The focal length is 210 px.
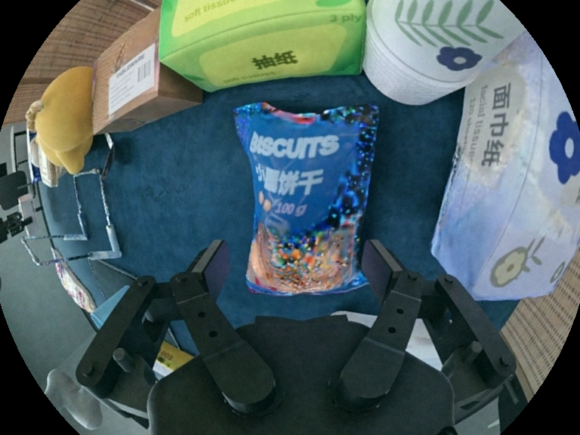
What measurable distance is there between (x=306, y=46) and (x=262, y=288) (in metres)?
0.19

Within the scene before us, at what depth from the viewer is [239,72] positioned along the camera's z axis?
122 mm

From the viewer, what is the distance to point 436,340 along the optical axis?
64mm

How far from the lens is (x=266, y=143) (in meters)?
0.13

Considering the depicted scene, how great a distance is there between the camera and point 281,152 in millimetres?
129

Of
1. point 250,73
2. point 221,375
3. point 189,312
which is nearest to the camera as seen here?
point 221,375

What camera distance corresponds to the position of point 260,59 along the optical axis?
0.11m

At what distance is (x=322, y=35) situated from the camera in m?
0.09

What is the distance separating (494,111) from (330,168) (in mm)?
117

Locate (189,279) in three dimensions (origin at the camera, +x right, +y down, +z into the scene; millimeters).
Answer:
(-43, 26, 78)

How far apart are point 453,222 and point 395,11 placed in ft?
0.43

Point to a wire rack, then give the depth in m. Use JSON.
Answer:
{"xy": [107, 254], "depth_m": 0.244}

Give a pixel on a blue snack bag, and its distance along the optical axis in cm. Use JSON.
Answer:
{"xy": [322, 239], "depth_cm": 13.9}

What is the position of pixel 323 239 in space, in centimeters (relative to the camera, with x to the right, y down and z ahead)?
(2.3, 1.5, 13.9)

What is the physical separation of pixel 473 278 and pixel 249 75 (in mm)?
195

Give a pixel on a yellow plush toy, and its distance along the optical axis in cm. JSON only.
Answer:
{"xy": [76, 131], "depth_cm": 12.7}

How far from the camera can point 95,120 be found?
5.18 inches

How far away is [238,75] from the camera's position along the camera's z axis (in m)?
0.13

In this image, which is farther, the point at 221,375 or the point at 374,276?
the point at 374,276
